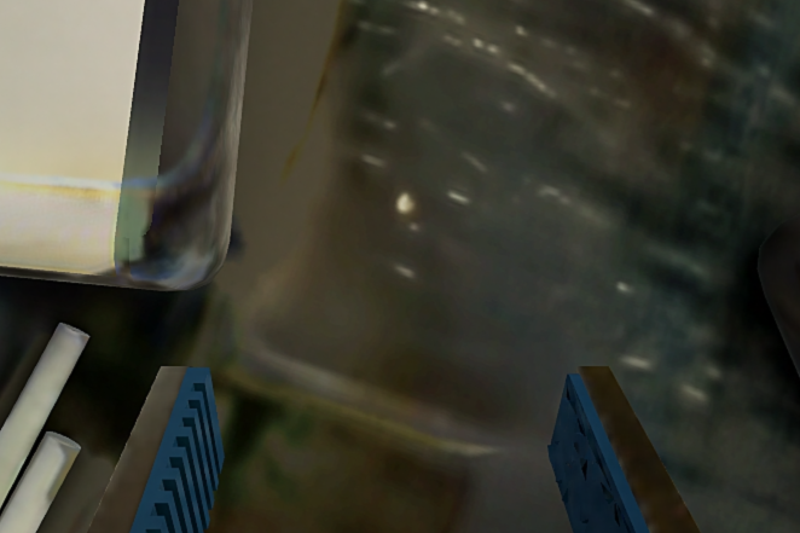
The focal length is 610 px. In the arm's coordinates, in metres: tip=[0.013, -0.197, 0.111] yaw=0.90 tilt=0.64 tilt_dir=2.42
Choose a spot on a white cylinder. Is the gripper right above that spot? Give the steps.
White cylinder: at (33, 493)
Going straight down, the gripper lands at: (356, 348)
Gap right in the image ~ -0.138 m
Gap up in the image ~ -0.060 m
Image right, in the arm's axes = (cos(yaw), sin(yaw)) = (cos(0.90), sin(0.90)) = (0.622, 0.783)
Image up, in the arm's axes = (-sin(yaw), cos(yaw)) = (-0.783, 0.622)
Move = gap right * image right + gap up * image up = -0.138 * (0.622, 0.783) + (-0.060) * (-0.783, 0.622) = (-0.039, -0.145) m
Target = tip + move = (0.013, -0.197) + (-0.039, -0.145) = (-0.026, -0.342) m
Length of the move = sqrt((-0.039)**2 + (-0.145)**2) = 0.150 m
Lined up (within 0.02 m)? 0.150 >= 0.02, so no
